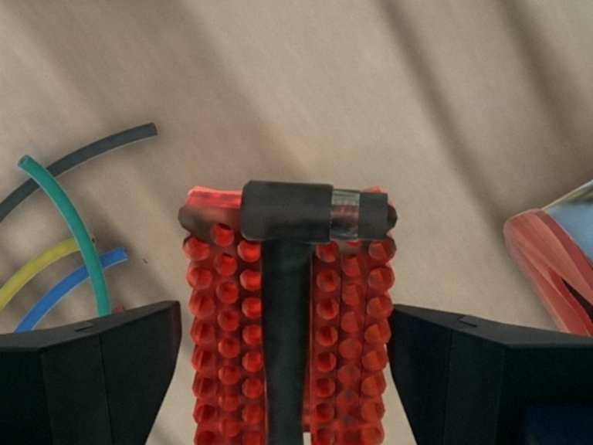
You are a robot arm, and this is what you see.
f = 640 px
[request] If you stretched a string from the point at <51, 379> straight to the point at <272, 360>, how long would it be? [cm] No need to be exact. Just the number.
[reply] 6
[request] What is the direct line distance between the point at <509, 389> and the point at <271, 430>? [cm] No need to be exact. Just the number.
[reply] 8
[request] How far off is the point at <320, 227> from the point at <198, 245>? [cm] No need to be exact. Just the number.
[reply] 4
